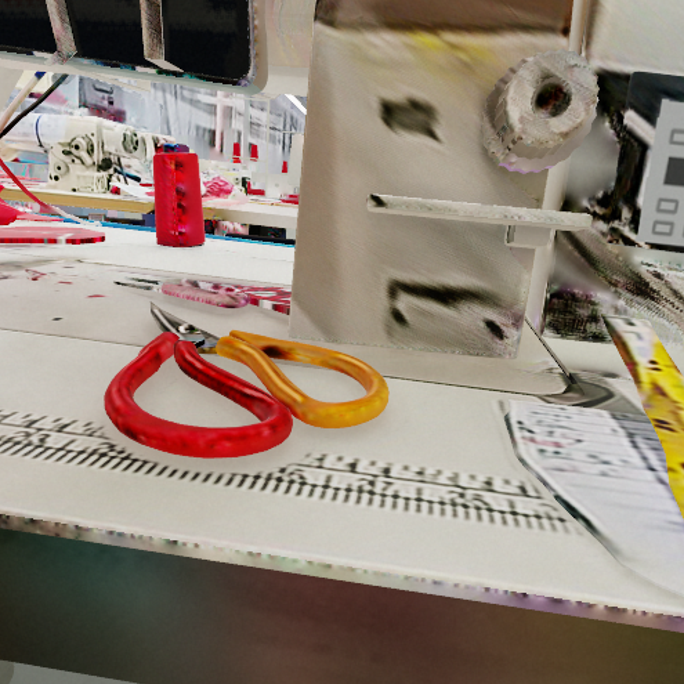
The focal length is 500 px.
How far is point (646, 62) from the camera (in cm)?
22.3
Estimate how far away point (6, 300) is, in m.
0.284
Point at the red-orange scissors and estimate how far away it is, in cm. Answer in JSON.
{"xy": [277, 426], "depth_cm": 15.0}
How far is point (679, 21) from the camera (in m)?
0.220
